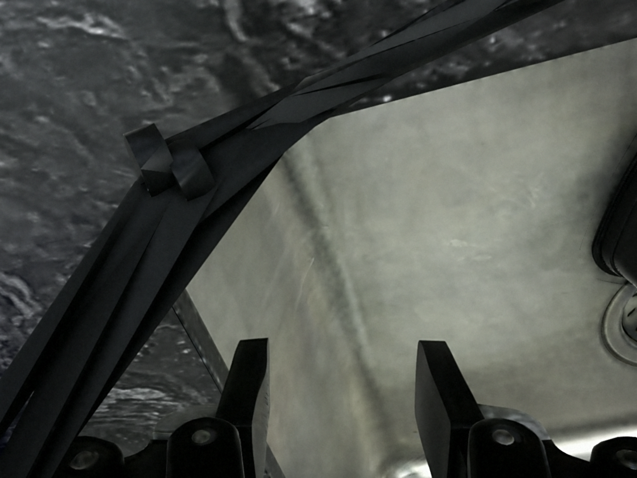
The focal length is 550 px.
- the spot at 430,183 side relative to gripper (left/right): right
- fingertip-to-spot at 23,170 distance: 11 cm
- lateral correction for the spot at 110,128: left
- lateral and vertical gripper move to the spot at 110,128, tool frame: 6 cm to the left / 6 cm up
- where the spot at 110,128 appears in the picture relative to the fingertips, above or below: above
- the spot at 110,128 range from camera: 15 cm
